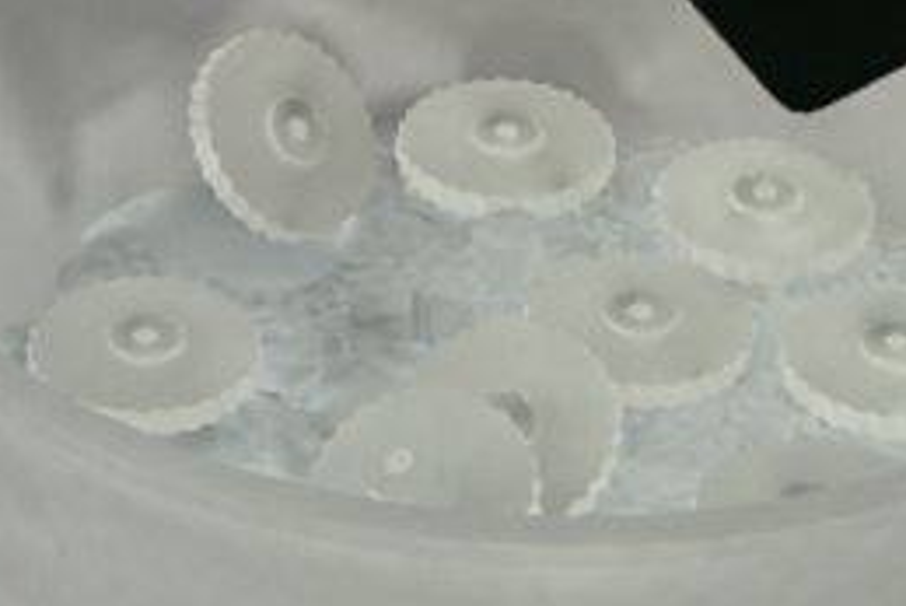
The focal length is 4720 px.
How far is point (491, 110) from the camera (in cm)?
34.7
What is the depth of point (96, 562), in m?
0.290
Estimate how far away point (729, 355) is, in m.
0.324
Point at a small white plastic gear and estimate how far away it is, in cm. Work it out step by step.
Pixel: (494, 162)
Opposite edges: (395, 147), (615, 147)
Span in the image = 615 - 395 = 220 px
Real span: about 1.6 cm
Depth = focal length * real span / span in the image = 4720 * 1.6 / 220 = 34.3 cm
